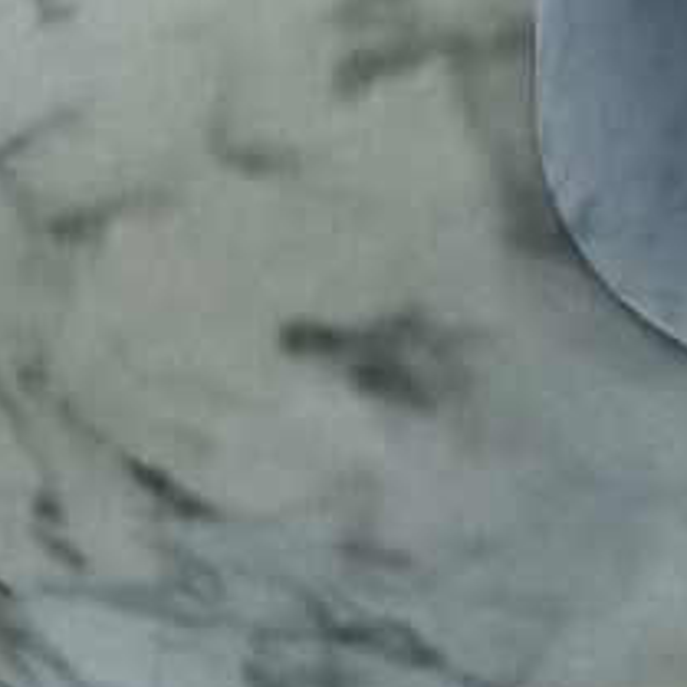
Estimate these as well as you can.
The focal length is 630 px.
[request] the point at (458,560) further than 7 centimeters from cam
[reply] Yes
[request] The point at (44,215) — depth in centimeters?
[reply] 11.3
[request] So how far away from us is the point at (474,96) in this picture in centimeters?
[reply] 9.3
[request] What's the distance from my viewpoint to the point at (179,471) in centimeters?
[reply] 11.1
